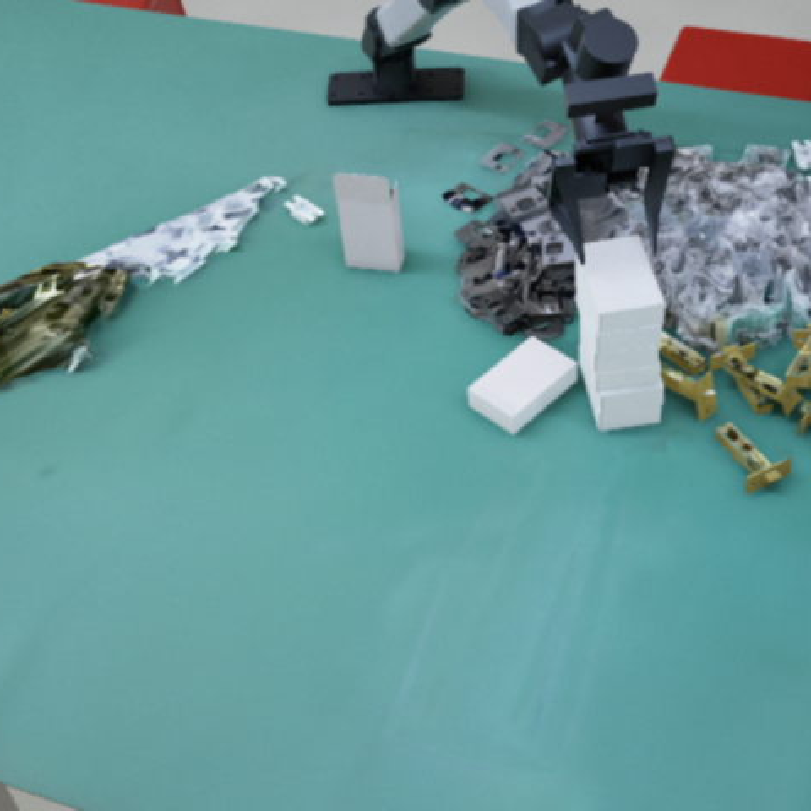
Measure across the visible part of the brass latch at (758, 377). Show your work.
Physical size ≈ 9.1 cm
Opposite edges: (730, 356), (795, 404)
Size in the image = √((795 - 730)² + (404 - 356)²) = 81 px
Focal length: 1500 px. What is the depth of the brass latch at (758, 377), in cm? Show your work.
Depth = focal length × physical size / size in the image = 1500 × 9.1 / 81 = 168.5 cm
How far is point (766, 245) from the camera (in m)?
1.833
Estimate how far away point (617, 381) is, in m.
1.647
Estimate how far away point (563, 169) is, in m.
1.541
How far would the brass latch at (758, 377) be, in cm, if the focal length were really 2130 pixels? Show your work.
Depth = focal length × physical size / size in the image = 2130 × 9.1 / 81 = 239.3 cm
